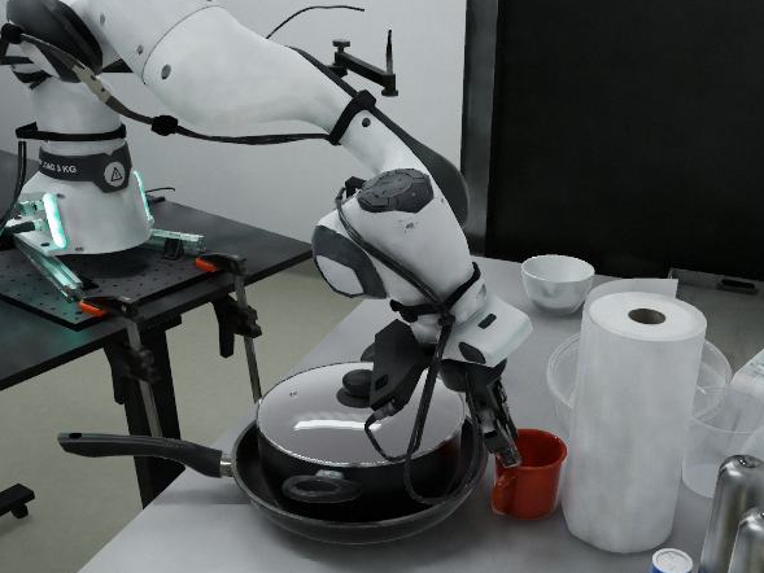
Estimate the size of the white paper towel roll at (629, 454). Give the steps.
True span ≈ 32.5 cm
Opposite edges: (618, 552), (649, 278)
Span in the image = √((649 − 618)² + (552 − 278)²) = 276 px
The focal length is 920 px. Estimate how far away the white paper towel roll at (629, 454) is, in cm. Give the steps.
Distance from the camera = focal length × true span / span in the image = 920 × 32.5 / 276 = 108.3 cm
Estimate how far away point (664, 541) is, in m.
1.101
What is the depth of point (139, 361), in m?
1.272
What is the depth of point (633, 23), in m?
1.659
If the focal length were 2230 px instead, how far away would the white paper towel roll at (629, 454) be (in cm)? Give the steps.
Distance from the camera = focal length × true span / span in the image = 2230 × 32.5 / 276 = 262.6 cm
